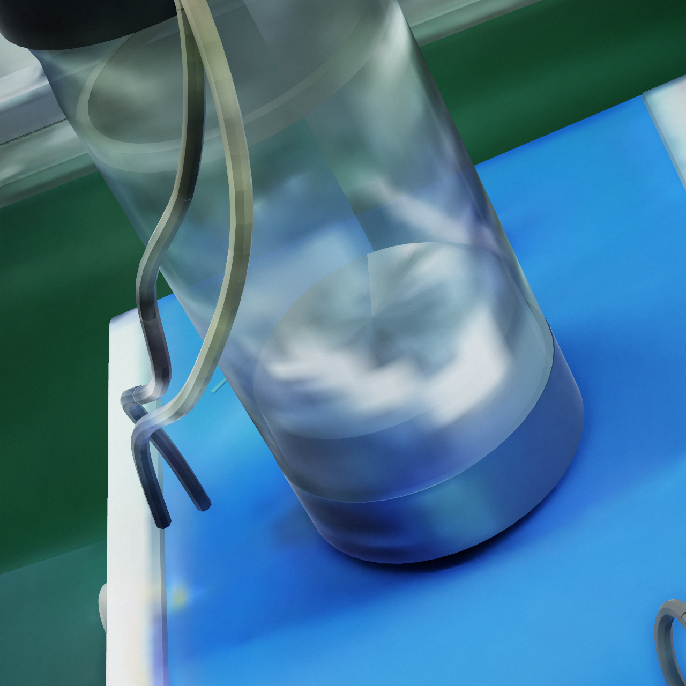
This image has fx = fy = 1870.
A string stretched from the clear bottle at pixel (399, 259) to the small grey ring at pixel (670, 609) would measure 92 millimetres.
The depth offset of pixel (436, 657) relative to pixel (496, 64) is -410 millimetres.
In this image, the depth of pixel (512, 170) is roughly 561 millimetres.
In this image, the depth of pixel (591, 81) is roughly 793 millimetres.
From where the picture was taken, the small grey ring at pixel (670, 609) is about 378 millimetres away.
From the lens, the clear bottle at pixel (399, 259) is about 397 millimetres away.
